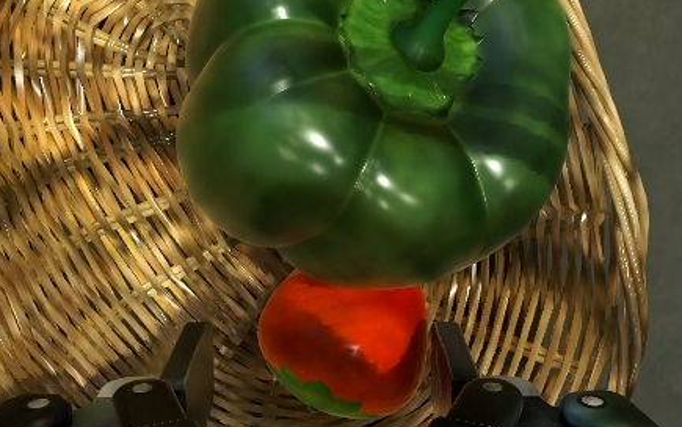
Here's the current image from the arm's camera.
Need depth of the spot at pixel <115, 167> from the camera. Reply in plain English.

Relative to the camera, the spot at pixel <115, 167> sits at a depth of 21.9 cm.

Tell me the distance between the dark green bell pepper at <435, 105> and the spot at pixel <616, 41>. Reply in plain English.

From the dark green bell pepper at <435, 105> to the spot at pixel <616, 41> it is 12.1 cm.

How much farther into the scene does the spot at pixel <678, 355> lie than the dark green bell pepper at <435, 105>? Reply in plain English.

Along the optical axis, the spot at pixel <678, 355> is offset behind the dark green bell pepper at <435, 105> by 12.3 cm.

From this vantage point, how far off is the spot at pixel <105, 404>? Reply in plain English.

The spot at pixel <105, 404> lies at roughly 16.5 cm from the camera.

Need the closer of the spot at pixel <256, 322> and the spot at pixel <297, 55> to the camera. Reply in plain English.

Of the spot at pixel <297, 55> and the spot at pixel <256, 322>, the one nearer the lens is the spot at pixel <297, 55>.

